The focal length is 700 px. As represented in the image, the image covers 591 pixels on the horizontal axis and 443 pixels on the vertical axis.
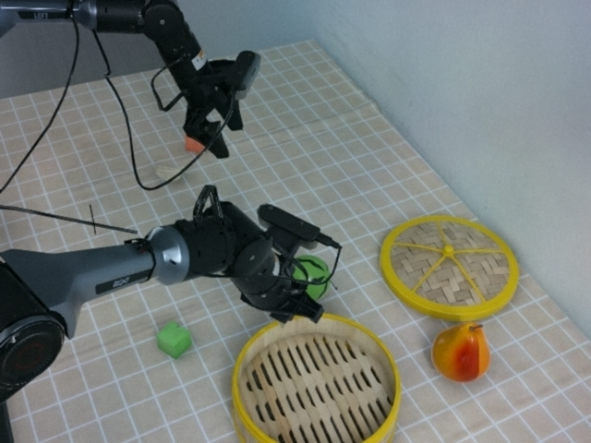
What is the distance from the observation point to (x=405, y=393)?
960 mm

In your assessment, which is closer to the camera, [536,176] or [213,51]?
[536,176]

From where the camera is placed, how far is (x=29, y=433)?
2.957 feet

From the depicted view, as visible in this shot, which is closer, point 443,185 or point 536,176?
point 536,176

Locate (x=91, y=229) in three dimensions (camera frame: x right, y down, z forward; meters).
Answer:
(-0.342, 0.013, 1.172)

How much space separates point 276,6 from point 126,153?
2.305 feet

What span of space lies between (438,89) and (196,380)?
0.65m

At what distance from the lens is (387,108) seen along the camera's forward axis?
1410 millimetres

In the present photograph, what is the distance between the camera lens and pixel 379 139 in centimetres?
137.3

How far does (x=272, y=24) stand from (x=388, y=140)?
2.170 feet

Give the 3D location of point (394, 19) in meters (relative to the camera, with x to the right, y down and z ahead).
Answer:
(0.184, -0.374, 1.292)

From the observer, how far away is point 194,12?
2.60 metres

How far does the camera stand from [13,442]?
89.8 cm

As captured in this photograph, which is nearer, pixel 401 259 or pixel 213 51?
pixel 401 259

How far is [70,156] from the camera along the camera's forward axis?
1309 mm

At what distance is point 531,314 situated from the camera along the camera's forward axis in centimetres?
106.7

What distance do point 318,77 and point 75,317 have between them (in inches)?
42.47

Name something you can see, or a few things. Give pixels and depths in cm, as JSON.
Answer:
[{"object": "green block", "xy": [179, 340], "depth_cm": 97.5}, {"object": "orange red pear", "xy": [460, 363], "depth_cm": 93.2}, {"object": "yellow rimmed bamboo steamer lid", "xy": [464, 280], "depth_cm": 107.6}]
